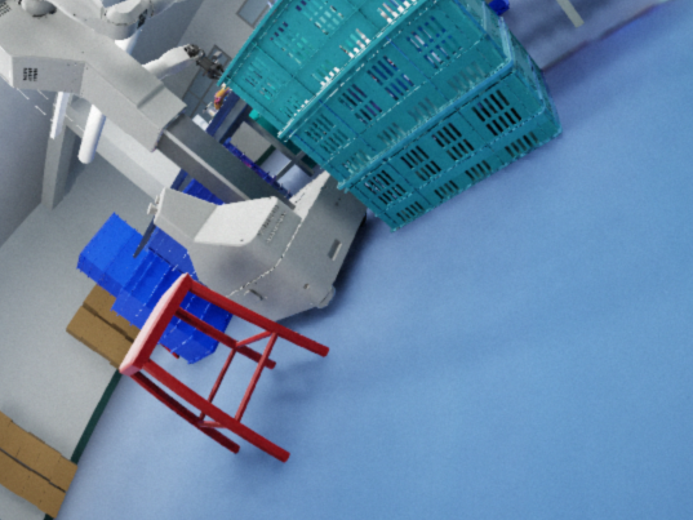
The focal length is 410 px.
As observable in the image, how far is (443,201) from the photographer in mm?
1158

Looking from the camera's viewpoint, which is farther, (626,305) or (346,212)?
(346,212)

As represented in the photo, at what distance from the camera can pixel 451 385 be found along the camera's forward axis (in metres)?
0.716

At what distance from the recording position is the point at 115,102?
47.22 inches

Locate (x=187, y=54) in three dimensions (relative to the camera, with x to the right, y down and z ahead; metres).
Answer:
(-0.757, -0.954, 1.659)

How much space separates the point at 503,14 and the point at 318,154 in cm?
172.4

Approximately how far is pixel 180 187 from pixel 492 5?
2.329 m

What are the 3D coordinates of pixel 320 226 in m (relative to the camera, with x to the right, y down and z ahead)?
(-0.084, -0.108, 1.318)

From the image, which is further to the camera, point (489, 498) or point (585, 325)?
point (585, 325)

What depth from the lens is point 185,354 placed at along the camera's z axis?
231.5 cm

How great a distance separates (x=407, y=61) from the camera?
88.7 cm

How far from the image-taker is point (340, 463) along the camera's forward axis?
0.808 m

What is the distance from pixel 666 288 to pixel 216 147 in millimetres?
1374

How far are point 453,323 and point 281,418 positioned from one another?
609 mm

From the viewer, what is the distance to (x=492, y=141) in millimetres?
978

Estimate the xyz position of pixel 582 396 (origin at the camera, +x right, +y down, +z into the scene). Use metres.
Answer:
(0.331, 0.197, 0.489)

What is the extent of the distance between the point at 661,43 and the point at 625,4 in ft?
1.376

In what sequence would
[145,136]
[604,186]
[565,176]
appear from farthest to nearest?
1. [145,136]
2. [565,176]
3. [604,186]

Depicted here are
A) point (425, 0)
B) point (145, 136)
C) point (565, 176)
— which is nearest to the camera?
point (425, 0)

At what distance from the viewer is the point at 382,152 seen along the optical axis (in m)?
1.091

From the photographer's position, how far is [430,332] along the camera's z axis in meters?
0.863

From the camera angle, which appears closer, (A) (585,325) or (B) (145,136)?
(A) (585,325)

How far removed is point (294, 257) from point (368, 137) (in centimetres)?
41.6
